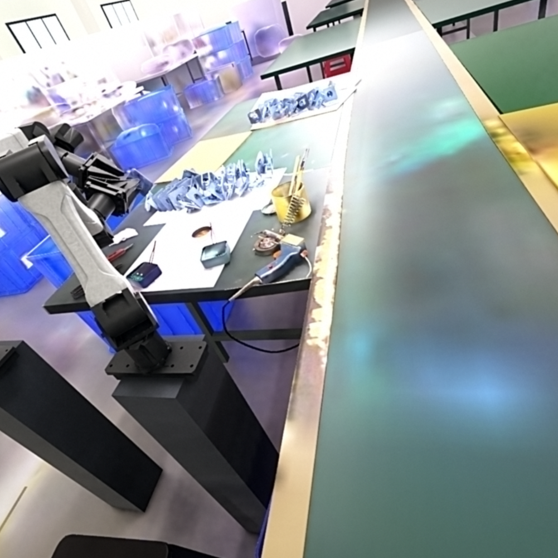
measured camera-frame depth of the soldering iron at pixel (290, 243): 0.81 m.
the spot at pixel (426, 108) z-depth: 1.29 m.
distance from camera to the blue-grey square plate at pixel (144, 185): 0.98 m.
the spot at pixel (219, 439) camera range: 0.73 m.
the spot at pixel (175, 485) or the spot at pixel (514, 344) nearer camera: The spot at pixel (514, 344).
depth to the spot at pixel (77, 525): 1.26 m.
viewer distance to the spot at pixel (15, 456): 1.58 m.
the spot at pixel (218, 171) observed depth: 1.30 m.
